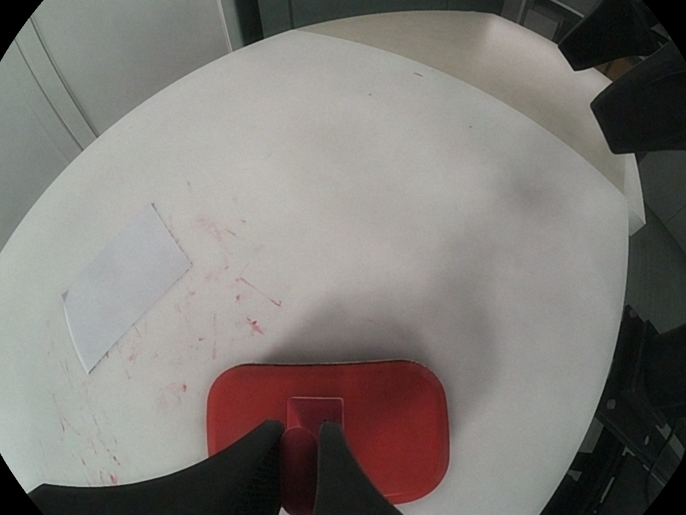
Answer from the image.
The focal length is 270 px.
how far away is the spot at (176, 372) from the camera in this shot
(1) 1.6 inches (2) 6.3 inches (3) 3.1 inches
2
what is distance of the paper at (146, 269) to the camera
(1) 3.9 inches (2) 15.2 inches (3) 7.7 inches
3
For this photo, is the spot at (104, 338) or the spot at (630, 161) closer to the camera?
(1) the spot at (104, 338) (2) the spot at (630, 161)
1
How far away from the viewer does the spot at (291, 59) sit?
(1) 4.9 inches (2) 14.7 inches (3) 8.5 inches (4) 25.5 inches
2
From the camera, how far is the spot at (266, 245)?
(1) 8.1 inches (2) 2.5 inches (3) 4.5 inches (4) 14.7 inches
1
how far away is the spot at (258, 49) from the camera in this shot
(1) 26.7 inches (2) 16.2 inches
2
